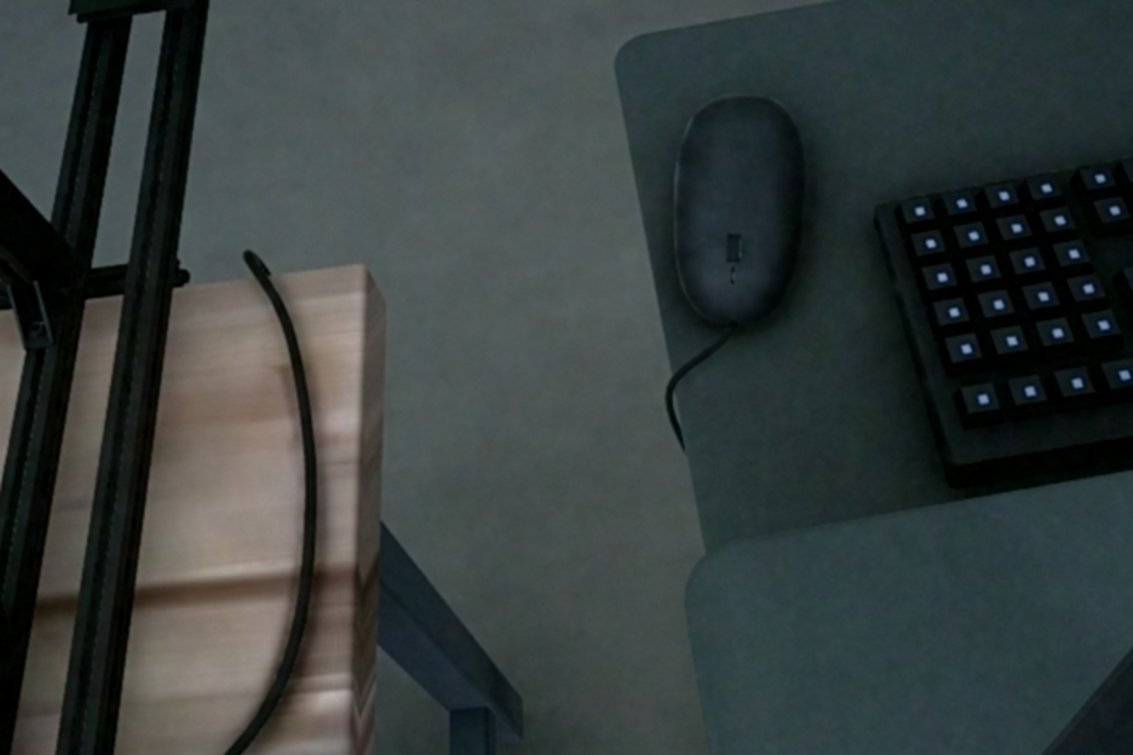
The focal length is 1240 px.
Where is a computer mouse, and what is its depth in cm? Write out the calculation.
Location: (736, 276)
Edge pixels: (675, 208), (804, 208)
Size in pixels = 804 - 675 = 129 px
True size ≈ 6.0 cm
Distance from the camera = focal length * true size / size in pixels = 1240 * 6.0 / 129 = 57.7 cm
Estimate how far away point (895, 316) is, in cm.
56.4
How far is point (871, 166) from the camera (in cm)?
60.4
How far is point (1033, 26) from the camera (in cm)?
63.0
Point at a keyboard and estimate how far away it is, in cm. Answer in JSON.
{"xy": [1120, 367], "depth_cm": 50.1}
